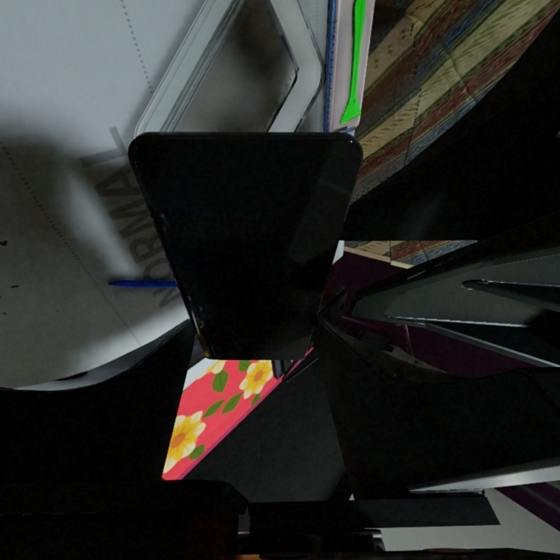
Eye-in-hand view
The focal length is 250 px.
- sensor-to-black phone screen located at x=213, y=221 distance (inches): 3.4
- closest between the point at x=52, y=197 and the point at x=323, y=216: point at x=323, y=216
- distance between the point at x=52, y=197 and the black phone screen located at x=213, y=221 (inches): 5.6
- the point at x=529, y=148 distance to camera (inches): 4.1
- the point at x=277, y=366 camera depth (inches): 18.9
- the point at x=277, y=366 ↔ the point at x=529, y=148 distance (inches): 17.6
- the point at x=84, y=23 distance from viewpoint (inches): 4.9
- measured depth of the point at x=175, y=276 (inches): 4.3
